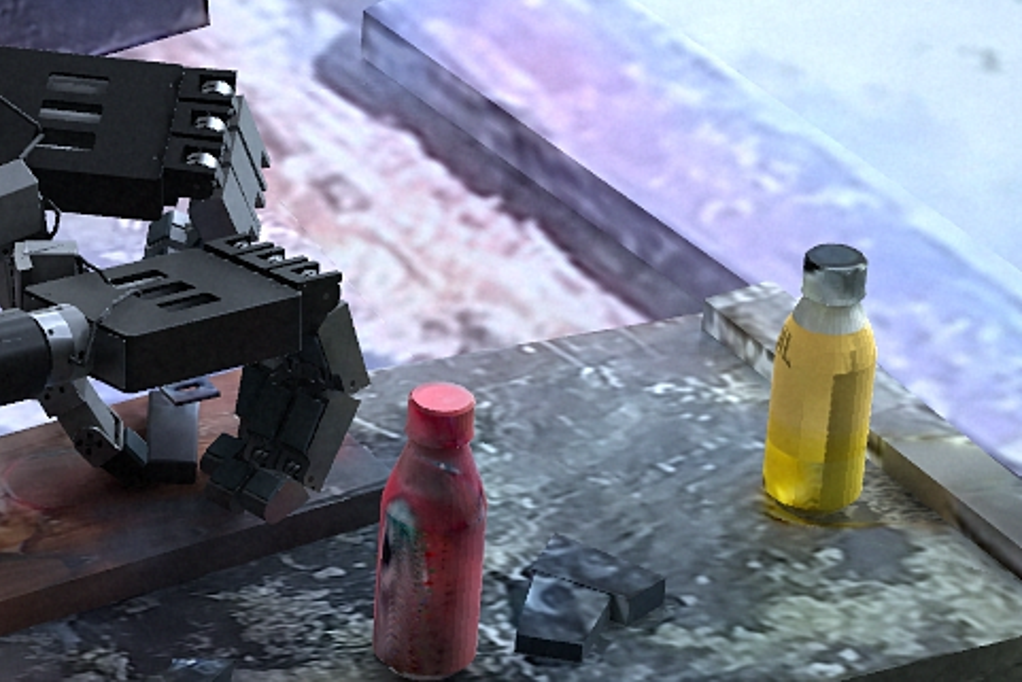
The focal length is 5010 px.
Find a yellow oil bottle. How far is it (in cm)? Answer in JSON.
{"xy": [804, 483], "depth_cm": 289.9}
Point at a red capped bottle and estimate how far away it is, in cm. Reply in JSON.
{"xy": [411, 627], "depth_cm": 272.1}
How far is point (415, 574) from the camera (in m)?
2.706
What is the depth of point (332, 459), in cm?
282.0
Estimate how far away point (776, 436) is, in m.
2.901
